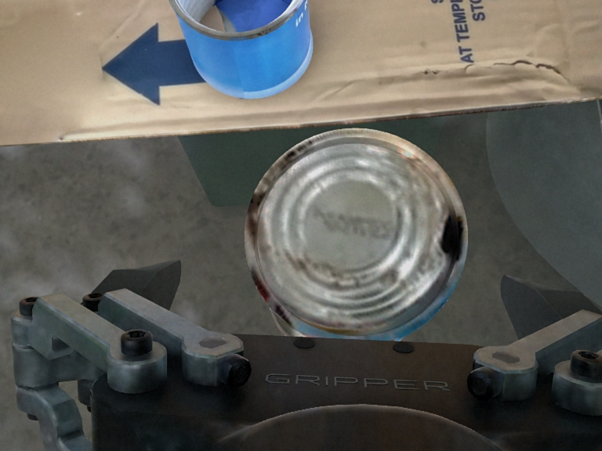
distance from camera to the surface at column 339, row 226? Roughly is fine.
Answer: 0.25 m
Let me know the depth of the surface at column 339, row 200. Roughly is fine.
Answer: 0.25 m
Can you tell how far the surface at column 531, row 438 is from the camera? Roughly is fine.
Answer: 0.11 m
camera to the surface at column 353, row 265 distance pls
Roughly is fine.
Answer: 0.24 m
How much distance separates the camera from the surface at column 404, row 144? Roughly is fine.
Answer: 0.25 m
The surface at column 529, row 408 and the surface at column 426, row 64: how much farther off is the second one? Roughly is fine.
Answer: 0.25 m
